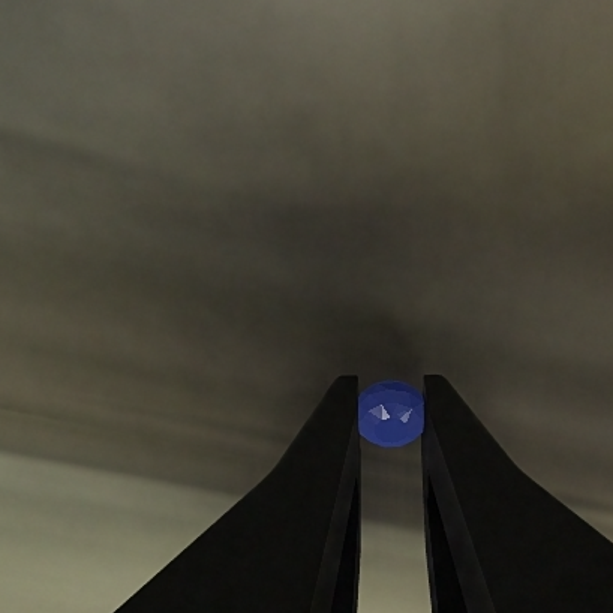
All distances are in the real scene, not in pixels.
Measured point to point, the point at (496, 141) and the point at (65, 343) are 69 mm apart.
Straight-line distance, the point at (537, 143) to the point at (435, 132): 13 mm.
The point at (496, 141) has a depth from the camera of 99 mm.
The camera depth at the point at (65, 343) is 120 mm.
